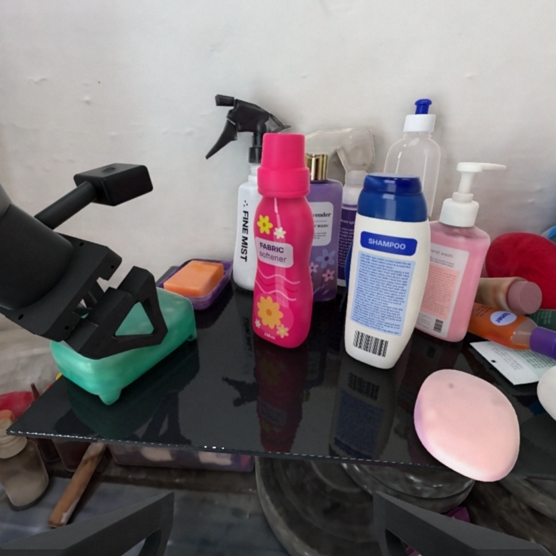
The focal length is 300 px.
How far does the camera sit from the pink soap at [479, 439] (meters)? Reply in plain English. The pink soap at [479, 439] has a depth from the camera of 0.201 meters.
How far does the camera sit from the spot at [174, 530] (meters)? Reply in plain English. The spot at [174, 530] has a depth from the camera of 0.421 meters.
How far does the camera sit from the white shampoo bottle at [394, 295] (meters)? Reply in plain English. The white shampoo bottle at [394, 295] has a depth from the camera of 0.251 meters.
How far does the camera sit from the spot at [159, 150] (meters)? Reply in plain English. The spot at [159, 150] has a depth from the camera of 0.413 meters.
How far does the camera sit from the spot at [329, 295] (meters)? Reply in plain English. The spot at [329, 295] has a depth from the camera of 0.396 meters.
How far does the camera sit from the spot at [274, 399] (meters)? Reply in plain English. The spot at [274, 399] has a depth from the camera of 0.259 meters.
